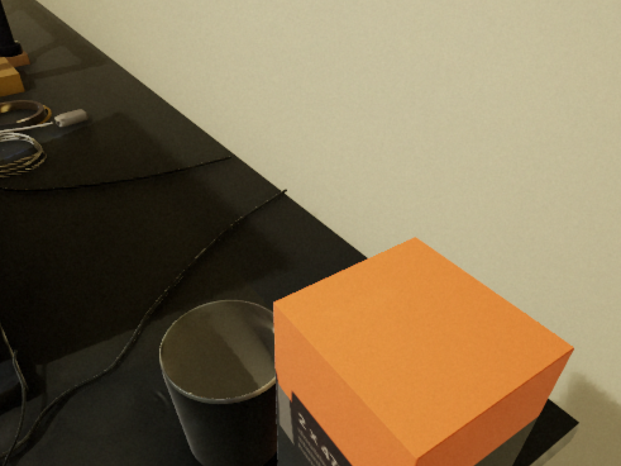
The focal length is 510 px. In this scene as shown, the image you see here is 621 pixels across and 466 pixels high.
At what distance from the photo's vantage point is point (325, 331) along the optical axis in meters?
0.209

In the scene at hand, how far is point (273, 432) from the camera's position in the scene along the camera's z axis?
12.34 inches

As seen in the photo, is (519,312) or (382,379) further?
(519,312)

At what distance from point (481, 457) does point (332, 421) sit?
0.063 meters

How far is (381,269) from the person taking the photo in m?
0.242

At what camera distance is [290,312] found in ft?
0.713

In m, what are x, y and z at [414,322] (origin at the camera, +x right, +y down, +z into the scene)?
(0.043, 0.037, 0.215)

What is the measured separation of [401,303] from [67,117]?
687 mm

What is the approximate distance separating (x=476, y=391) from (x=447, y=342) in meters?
0.024

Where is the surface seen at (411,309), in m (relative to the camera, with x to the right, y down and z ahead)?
(0.043, 0.033, 0.221)

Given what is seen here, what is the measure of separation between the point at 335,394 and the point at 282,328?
0.038 metres

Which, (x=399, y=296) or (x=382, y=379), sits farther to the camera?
(x=399, y=296)

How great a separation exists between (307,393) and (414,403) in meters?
0.057

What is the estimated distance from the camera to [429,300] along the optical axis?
22.6 cm

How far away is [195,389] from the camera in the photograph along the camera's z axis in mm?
341

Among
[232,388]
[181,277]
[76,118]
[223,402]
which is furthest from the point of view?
[76,118]

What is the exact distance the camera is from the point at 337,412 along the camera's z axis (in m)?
0.205

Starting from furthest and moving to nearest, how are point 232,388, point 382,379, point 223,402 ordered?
point 232,388
point 223,402
point 382,379

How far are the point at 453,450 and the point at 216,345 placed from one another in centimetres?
19.5

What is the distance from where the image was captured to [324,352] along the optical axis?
7.88 inches

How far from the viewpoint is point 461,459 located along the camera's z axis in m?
0.196

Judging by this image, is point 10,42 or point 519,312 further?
point 10,42

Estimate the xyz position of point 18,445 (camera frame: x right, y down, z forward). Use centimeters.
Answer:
(-19.9, 14.5, 33.1)
